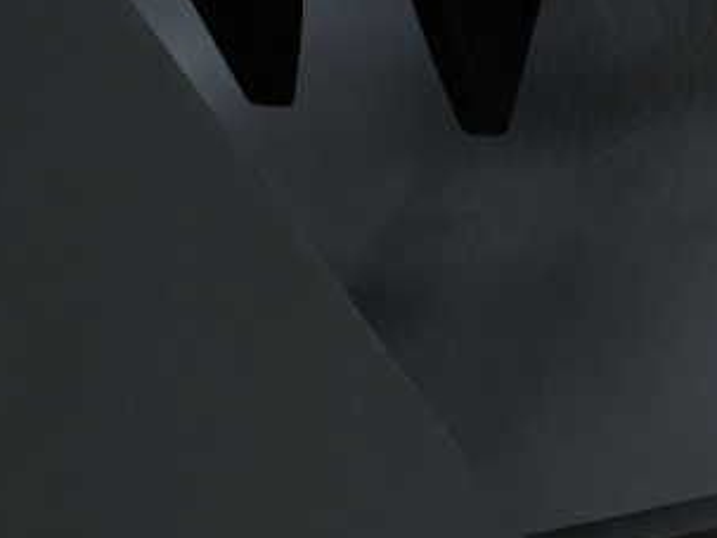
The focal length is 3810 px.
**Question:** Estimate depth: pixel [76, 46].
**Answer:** approximately 536 mm

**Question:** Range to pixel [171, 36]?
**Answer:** approximately 835 mm

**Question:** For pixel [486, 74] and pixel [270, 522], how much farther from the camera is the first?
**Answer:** approximately 146 mm

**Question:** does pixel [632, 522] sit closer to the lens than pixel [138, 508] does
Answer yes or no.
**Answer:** no

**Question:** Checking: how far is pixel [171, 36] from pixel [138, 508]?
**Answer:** approximately 302 mm

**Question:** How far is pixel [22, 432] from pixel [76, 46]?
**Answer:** approximately 56 mm

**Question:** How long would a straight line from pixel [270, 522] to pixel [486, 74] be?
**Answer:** approximately 169 mm

